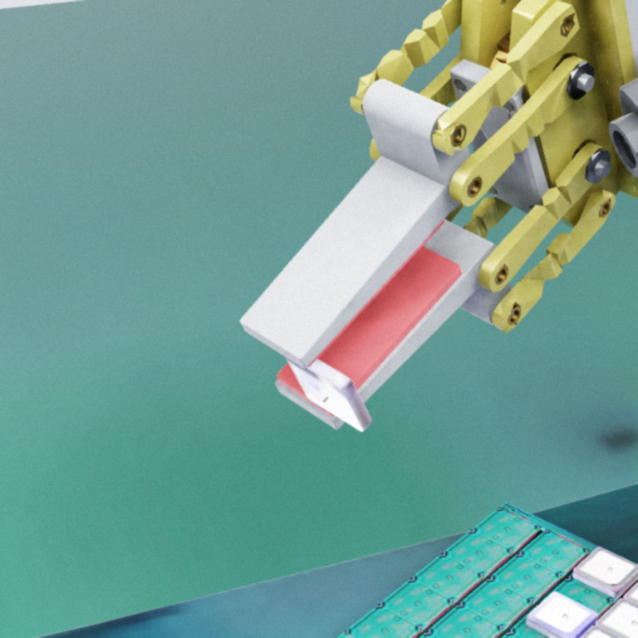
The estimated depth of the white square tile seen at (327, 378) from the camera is 0.35 meters.
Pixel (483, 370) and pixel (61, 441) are 0.66 meters apart.
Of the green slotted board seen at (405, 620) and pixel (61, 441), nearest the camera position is the green slotted board seen at (405, 620).
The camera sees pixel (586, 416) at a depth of 2.08 meters.
